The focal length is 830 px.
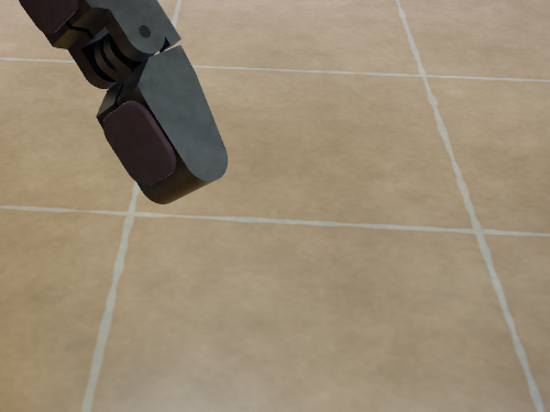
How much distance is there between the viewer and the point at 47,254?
1336mm

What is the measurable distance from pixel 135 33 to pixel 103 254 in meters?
1.080

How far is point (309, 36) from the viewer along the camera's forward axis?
2.114 meters

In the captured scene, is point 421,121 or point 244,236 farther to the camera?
point 421,121

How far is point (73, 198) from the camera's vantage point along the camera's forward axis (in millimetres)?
1470

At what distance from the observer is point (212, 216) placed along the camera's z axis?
57.22 inches

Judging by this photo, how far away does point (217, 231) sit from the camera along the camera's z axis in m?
1.420

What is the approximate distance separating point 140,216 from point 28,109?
18.33 inches

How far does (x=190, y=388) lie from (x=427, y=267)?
0.464m

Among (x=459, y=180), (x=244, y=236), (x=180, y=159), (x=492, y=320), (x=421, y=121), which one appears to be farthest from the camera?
(x=421, y=121)

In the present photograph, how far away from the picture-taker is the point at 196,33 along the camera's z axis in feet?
6.874

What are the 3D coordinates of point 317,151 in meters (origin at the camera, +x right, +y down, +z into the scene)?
(0.082, -0.109, 1.659)

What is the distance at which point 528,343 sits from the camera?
125.3cm

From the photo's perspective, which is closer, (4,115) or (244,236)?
(244,236)

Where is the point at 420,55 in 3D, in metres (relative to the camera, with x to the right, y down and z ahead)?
(0.348, -0.364, 2.056)

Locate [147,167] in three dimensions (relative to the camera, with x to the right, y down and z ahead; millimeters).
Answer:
(-48, -15, 312)

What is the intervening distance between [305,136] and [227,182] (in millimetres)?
238

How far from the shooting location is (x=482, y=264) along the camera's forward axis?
1398mm

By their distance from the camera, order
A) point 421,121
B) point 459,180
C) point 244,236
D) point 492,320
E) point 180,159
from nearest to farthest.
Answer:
point 180,159
point 492,320
point 244,236
point 459,180
point 421,121

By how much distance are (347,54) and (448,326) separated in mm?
948

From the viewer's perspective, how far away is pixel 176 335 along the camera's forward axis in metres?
1.206

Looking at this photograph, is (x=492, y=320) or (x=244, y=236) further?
(x=244, y=236)

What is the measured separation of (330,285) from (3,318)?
0.505 meters
